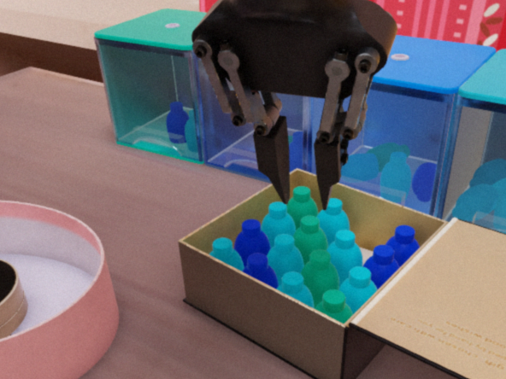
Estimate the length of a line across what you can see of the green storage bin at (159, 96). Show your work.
True span ~ 14.9 cm
Edges: (148, 150), (150, 12)
Span in pixels = sqrt((150 - 148)**2 + (150 - 12)**2) = 138 px
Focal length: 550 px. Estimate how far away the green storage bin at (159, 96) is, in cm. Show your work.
Depth = focal length * true span / span in pixels = 550 * 14.9 / 138 = 59.4 cm
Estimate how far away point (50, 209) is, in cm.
40.0
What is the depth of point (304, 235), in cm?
38.2
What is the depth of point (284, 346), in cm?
33.4
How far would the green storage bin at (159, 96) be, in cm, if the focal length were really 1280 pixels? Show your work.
Depth = focal length * true span / span in pixels = 1280 * 14.9 / 138 = 138.2 cm
